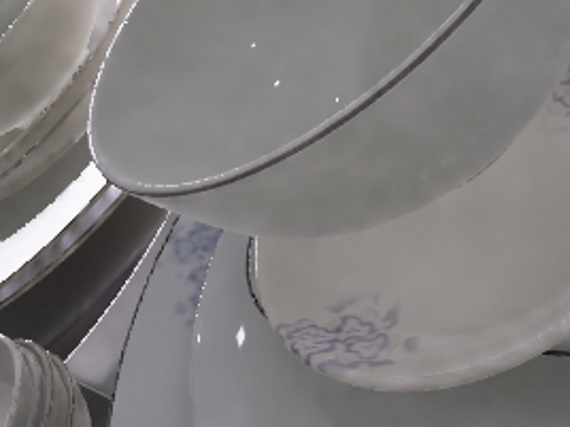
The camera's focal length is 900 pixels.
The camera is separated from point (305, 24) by 235 mm.
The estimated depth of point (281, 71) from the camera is 232 mm.
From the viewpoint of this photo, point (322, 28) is 234 mm away.
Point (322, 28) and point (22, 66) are 193 mm apart.
